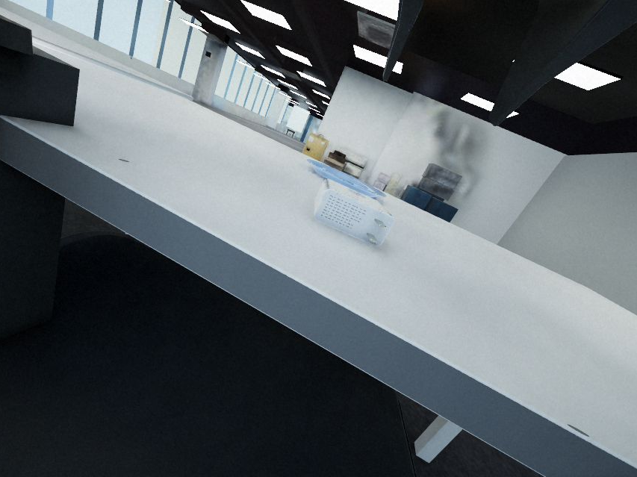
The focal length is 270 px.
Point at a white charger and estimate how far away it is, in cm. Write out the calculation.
Position in the image: (334, 199)
Edges: (315, 196), (390, 230)
Apparent size = √((390 - 315)² + (230 - 196)²) = 82 px
Actual size ≈ 6.7 cm
Depth = focal length · actual size / apparent size = 270 · 6.7 / 82 = 22.1 cm
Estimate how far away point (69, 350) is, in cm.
21.7
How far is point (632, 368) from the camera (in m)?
0.21
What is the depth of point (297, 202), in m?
0.24
